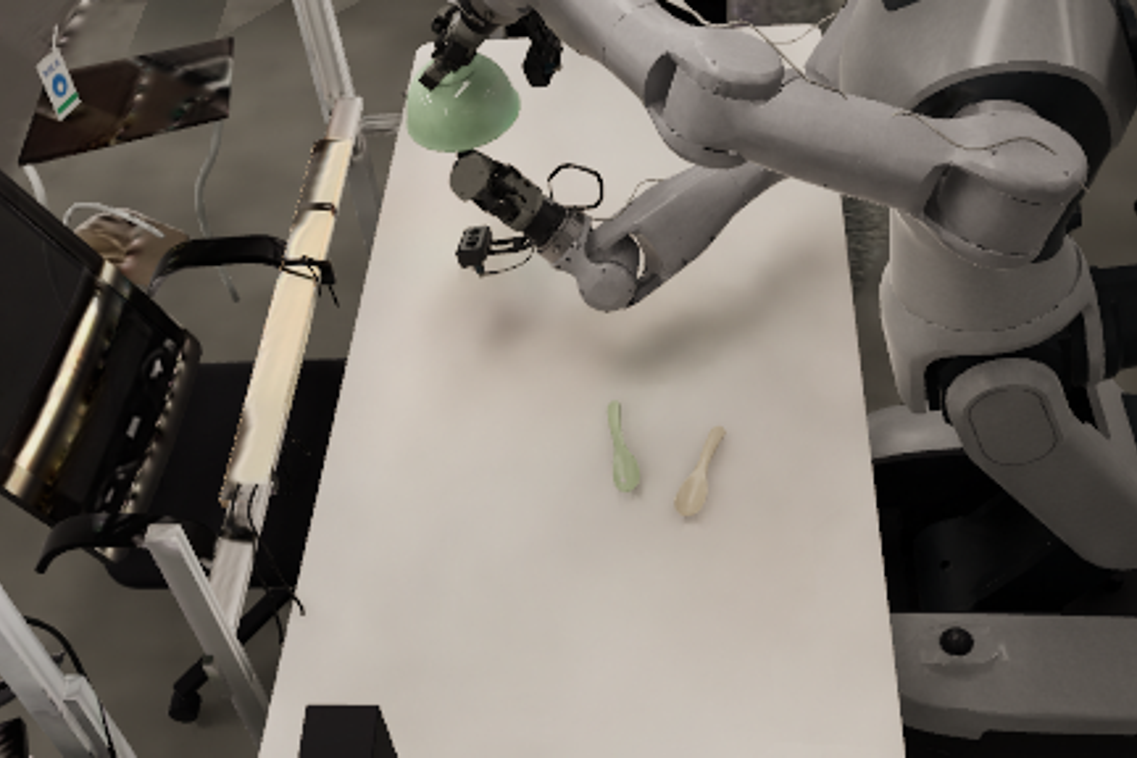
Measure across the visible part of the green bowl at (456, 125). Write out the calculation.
Physical size: about 14.2 cm
Edges: (408, 112), (517, 94)
Apparent size = sqrt((517 - 408)^2 + (112 - 94)^2) = 110 px
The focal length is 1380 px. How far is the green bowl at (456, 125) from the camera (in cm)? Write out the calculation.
Distance from the camera = focal length * physical size / apparent size = 1380 * 14.2 / 110 = 178.1 cm
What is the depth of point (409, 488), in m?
1.83
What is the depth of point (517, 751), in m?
1.56
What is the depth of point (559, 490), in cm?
179.7
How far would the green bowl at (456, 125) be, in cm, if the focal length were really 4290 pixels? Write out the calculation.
Distance from the camera = focal length * physical size / apparent size = 4290 * 14.2 / 110 = 553.8 cm
